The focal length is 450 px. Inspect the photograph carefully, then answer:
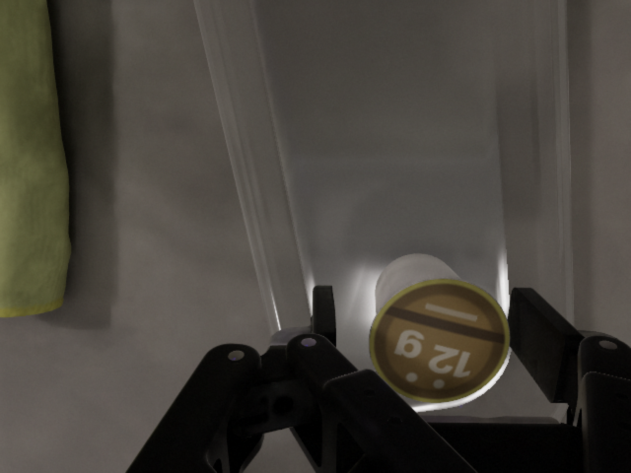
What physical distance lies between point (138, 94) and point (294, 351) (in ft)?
0.42

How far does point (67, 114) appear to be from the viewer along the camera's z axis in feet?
0.61

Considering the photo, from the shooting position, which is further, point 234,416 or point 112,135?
point 112,135

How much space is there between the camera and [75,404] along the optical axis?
0.23 metres

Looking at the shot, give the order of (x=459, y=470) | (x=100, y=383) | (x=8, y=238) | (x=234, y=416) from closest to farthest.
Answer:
1. (x=459, y=470)
2. (x=234, y=416)
3. (x=8, y=238)
4. (x=100, y=383)

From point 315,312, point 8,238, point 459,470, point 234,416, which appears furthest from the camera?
point 8,238

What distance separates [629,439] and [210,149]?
6.44 inches

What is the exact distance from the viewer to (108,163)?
0.19 m

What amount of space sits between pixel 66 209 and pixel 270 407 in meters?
0.13

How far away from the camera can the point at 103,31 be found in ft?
0.58

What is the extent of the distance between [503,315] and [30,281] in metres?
0.18

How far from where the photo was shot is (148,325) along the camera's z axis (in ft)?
0.69

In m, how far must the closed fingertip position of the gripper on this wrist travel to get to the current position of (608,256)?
0.09

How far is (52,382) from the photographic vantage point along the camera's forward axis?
22.3 centimetres

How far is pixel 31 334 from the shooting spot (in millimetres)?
215

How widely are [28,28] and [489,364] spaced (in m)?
0.20

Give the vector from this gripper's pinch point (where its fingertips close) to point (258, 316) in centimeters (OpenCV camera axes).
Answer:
(-6.5, 1.2, 3.9)

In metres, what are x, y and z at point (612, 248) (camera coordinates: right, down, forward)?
(0.128, 0.005, 0.193)

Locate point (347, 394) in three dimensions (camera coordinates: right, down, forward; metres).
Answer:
(0.006, 0.032, 0.091)

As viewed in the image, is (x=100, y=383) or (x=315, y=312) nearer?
(x=315, y=312)

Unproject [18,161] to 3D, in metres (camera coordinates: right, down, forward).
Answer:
(-0.109, -0.028, 0.165)

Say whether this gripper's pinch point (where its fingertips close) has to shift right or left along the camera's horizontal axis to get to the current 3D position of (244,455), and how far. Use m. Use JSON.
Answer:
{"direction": "left", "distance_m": 0.056}

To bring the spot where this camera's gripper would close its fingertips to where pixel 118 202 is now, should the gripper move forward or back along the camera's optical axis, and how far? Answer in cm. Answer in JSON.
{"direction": "forward", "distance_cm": 2.6}

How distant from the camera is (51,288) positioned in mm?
188

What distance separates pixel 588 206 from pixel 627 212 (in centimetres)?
1.7

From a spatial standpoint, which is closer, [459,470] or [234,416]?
[459,470]

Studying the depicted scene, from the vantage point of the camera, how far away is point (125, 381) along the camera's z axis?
0.22 metres
